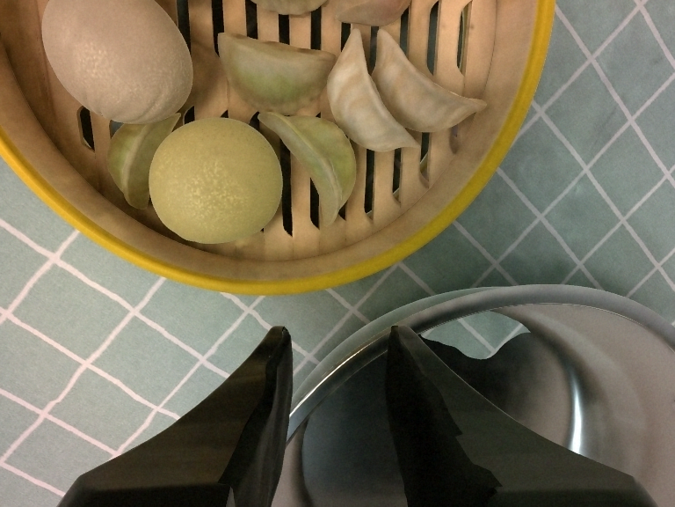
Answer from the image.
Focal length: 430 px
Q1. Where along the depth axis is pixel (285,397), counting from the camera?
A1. 9.9 cm

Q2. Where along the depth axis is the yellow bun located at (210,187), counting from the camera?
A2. 15.8 cm

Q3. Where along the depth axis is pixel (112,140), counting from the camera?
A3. 17.8 cm

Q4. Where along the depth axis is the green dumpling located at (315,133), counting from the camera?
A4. 17.9 cm

